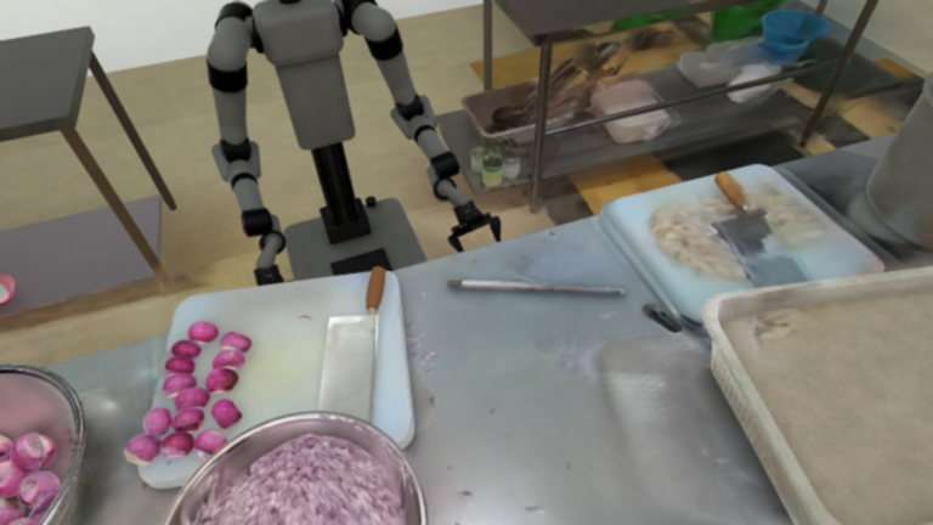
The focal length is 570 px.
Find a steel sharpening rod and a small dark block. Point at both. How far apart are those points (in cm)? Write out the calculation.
Steel sharpening rod: pixel (456, 283), depth ≈ 106.1 cm
Small dark block: pixel (657, 315), depth ≈ 100.1 cm
Difference across the image ≈ 36.0 cm
Depth difference = 106.1 - 100.1 = 6.0 cm
Total distance = √(difference across the image² + depth difference²) = √(36.0² + 6.0²) = 36.5 cm
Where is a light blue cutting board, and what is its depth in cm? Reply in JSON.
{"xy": [683, 282], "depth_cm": 102.6}
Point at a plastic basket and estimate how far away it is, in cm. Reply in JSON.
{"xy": [789, 485], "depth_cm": 72.4}
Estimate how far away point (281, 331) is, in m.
0.978
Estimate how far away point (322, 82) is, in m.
1.528
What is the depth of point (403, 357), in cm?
93.4
